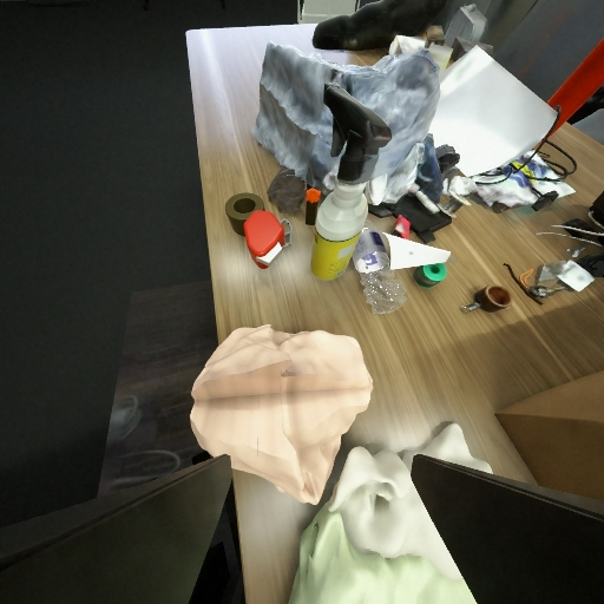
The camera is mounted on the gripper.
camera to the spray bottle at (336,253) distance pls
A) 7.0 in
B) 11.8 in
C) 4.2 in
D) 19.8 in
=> B
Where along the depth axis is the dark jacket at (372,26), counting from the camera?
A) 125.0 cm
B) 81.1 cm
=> B
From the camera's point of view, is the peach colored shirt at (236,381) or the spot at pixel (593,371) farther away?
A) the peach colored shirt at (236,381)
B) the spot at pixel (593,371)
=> B
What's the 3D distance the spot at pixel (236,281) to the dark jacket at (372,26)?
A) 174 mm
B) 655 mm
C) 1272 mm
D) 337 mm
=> C
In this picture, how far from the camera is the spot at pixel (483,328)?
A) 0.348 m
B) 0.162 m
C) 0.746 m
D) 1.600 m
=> A
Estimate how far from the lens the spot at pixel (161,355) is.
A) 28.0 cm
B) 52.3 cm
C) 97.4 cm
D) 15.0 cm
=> C
